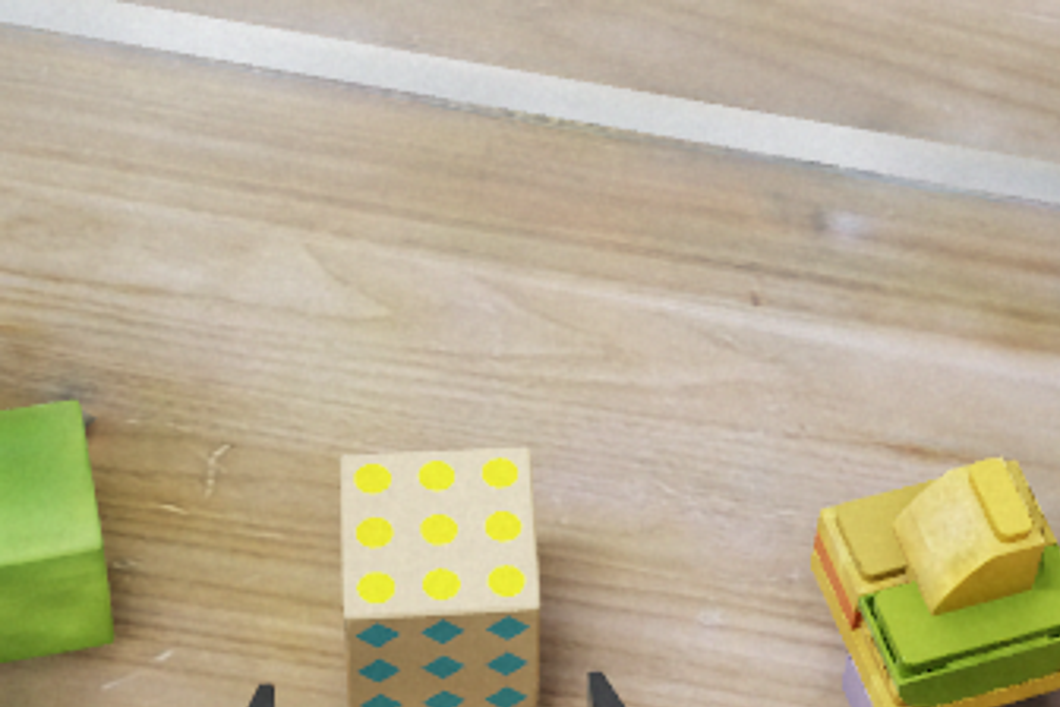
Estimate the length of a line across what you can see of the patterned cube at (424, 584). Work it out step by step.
Actual size ≈ 5.5 cm
Opposite edges: (344, 588), (538, 580)
Apparent size = √((538 − 344)² + (588 − 580)²) = 194 px
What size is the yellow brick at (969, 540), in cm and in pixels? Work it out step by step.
Actual size ≈ 4.0 cm
Opposite edges: (946, 470), (990, 602)
Apparent size = √((990 − 946)² + (602 − 470)²) = 139 px
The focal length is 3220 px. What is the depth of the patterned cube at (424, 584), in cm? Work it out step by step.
Depth = focal length × actual size ÷ apparent size = 3220 × 5.5 ÷ 194 = 91.3 cm
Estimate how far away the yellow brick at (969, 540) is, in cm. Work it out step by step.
Depth = focal length × actual size ÷ apparent size = 3220 × 4.0 ÷ 139 = 92.7 cm
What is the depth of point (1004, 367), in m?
1.05
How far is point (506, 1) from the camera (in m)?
1.13
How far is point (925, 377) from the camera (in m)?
1.05
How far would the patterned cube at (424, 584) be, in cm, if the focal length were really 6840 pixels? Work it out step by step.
Depth = focal length × actual size ÷ apparent size = 6840 × 5.5 ÷ 194 = 193.9 cm
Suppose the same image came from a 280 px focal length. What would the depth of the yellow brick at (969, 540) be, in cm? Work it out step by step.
Depth = focal length × actual size ÷ apparent size = 280 × 4.0 ÷ 139 = 8.1 cm
